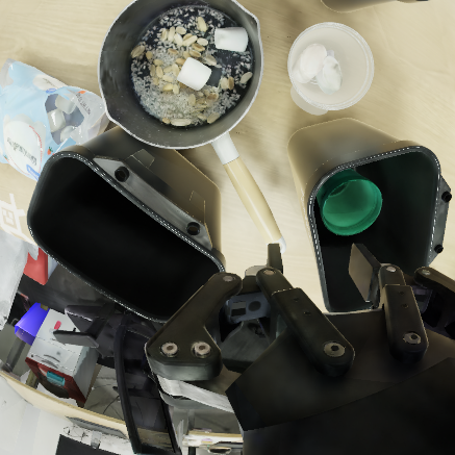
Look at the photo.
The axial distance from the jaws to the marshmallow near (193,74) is 12.8 centimeters.
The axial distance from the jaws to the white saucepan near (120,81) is 11.9 centimeters.
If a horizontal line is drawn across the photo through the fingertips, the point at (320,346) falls below it.
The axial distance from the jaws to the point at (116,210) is 14.4 centimeters.
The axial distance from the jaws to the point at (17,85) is 7.5 centimeters.
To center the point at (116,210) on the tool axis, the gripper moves 22.8 centimeters left and 1.0 centimeters down.
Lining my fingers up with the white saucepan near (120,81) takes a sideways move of 19.7 centimeters left.
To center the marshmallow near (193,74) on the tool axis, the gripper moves 11.0 centimeters left and 14.7 centimeters up.
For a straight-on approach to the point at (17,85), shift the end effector 33.9 centimeters left and 16.5 centimeters up.
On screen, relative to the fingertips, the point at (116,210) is higher.
